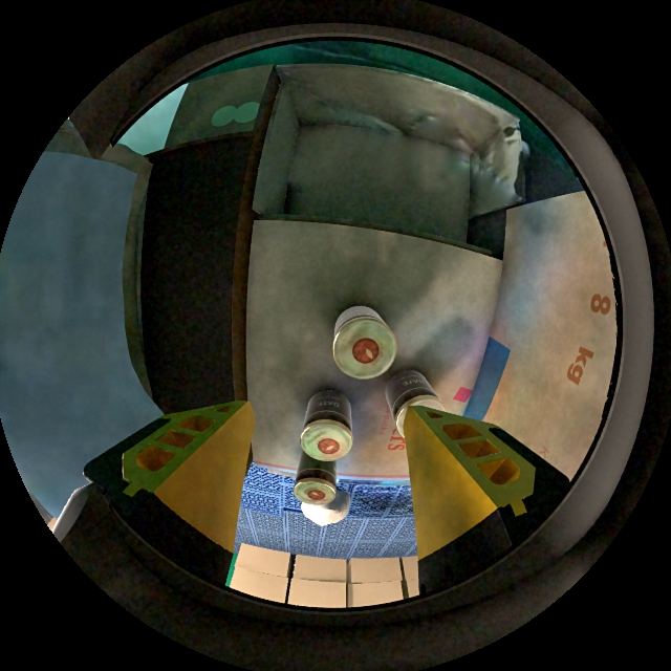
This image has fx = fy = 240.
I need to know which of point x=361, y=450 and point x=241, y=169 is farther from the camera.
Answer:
point x=361, y=450
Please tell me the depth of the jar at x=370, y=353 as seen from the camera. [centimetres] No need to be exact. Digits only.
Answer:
18
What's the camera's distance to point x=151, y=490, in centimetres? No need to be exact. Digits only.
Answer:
3
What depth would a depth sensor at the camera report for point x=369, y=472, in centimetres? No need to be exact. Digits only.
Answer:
29
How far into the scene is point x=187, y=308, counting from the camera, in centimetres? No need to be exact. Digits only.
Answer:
21
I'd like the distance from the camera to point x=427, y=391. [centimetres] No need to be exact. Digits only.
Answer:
20
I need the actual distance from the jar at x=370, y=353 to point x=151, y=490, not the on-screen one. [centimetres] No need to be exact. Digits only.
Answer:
16
